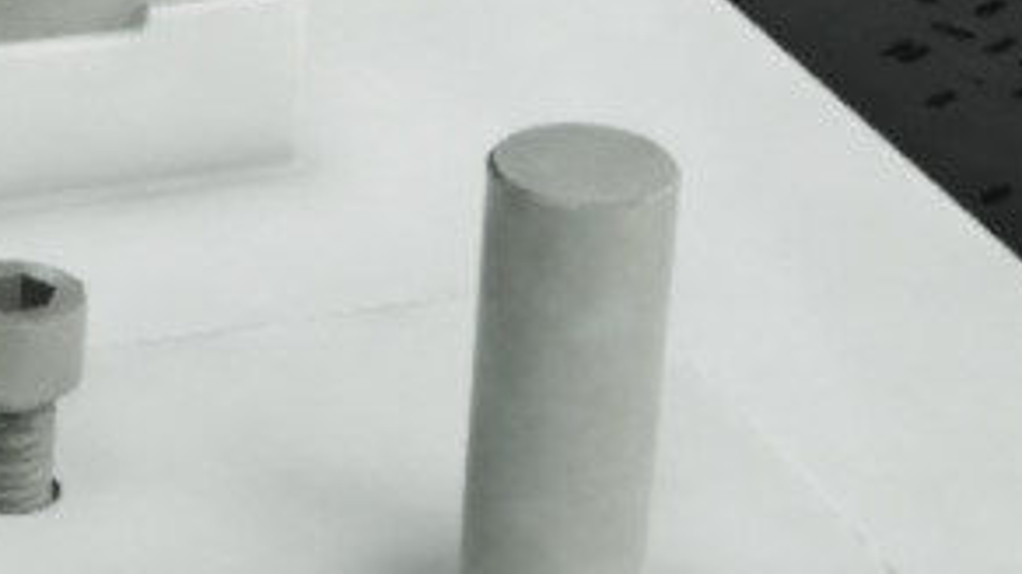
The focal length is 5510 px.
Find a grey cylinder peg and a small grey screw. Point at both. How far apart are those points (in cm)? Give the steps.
Grey cylinder peg: at (600, 309), depth ~ 45.3 cm
Small grey screw: at (5, 313), depth ~ 48.3 cm
Difference across the image ~ 5.0 cm
Depth difference = 48.3 - 45.3 = 3.0 cm
Total distance = sqrt(difference across the image**2 + depth difference**2) = sqrt(5.0**2 + 3.0**2) = 5.8 cm
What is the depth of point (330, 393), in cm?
50.5
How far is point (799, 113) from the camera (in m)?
0.58
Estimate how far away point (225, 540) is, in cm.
47.9
